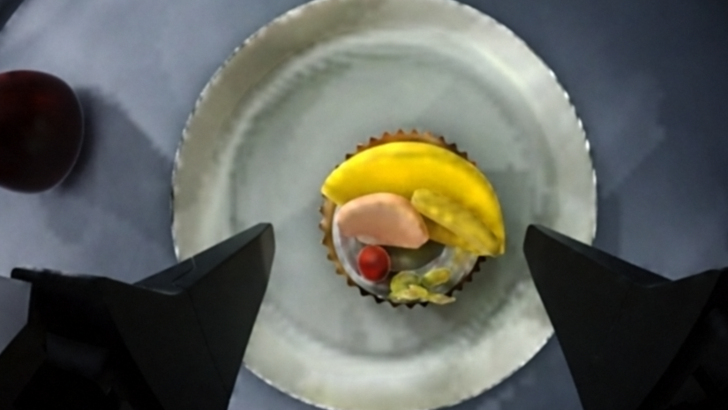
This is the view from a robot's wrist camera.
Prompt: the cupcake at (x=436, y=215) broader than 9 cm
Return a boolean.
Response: False

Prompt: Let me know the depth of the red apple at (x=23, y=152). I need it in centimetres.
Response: 11 cm.

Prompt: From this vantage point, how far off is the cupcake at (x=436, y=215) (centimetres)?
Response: 10 cm.

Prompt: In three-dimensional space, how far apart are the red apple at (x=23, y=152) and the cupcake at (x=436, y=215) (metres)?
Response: 0.20 m.

